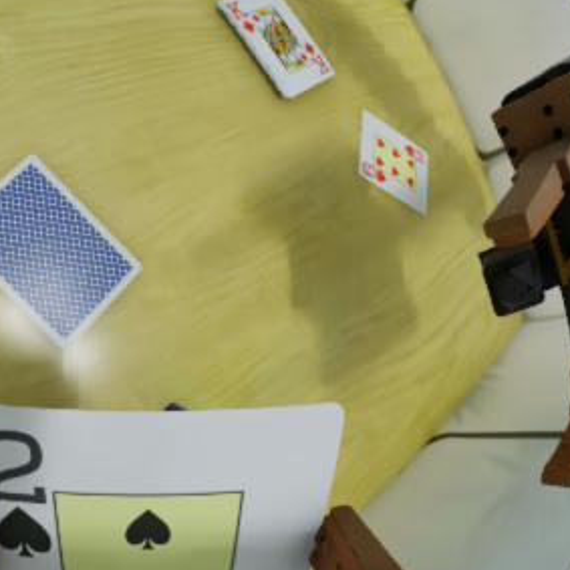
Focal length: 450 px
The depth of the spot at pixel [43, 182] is 20.2 cm.
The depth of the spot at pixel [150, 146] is 24.2 cm.
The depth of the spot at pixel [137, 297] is 23.1 cm.
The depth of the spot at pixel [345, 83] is 34.7 cm.
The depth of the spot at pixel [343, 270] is 32.0 cm.
